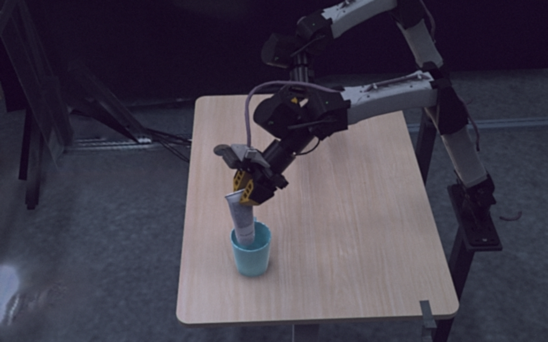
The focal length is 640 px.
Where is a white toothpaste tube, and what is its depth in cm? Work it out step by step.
Pixel: (244, 212)
Opposite edges: (232, 220), (253, 215)
Apparent size = √((253 − 232)² + (220 − 215)²) = 22 px
True size ≈ 4.5 cm
Depth = focal length × true size / apparent size = 640 × 4.5 / 22 = 130.9 cm
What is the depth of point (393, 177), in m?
1.673
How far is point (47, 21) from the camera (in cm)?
273.0
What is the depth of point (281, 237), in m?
1.524
